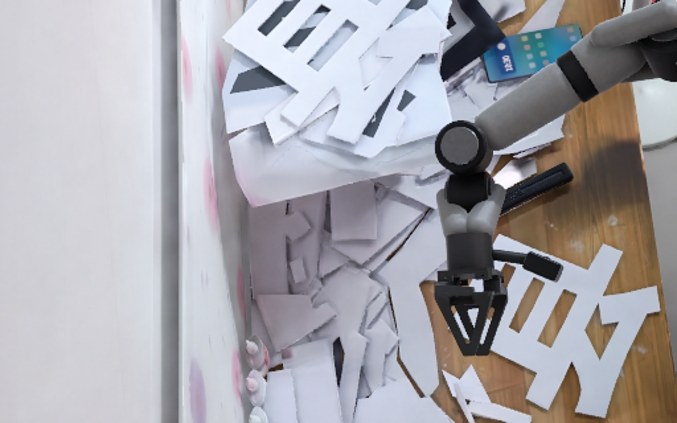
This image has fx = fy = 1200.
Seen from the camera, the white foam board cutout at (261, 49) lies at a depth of 1.69m.
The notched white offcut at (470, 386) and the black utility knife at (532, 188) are 0.32m apart.
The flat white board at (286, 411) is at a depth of 1.70m.
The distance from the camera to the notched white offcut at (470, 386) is 1.72m.
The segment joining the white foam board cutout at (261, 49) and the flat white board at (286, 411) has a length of 0.51m.
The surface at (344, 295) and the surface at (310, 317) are 0.06m apart.
